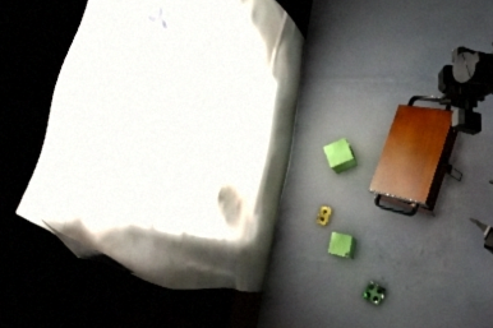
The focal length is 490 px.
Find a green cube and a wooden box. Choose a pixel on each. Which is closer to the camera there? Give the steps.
Green cube: at (339, 152), depth ≈ 122.9 cm
Wooden box: at (410, 169), depth ≈ 109.7 cm
Comparison: 109.7 < 122.9
Answer: wooden box
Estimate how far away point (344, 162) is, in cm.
122.1
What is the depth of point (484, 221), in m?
1.119
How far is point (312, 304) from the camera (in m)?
1.195
